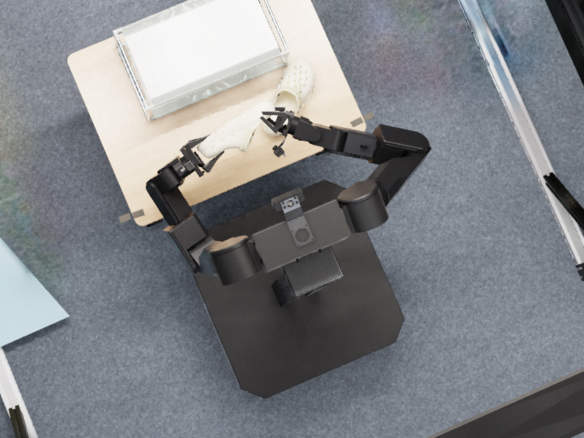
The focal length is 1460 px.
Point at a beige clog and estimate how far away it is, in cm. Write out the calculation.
Location: (235, 129)
Edge pixels: (230, 118), (248, 147)
Size in the image = sqrt((248 - 230)^2 + (147 - 118)^2) = 34 px
True size ≈ 10.2 cm
Depth = focal length * true size / size in the image = 1460 * 10.2 / 34 = 438.0 cm
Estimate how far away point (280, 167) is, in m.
4.630
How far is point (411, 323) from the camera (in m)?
5.203
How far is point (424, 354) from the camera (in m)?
5.190
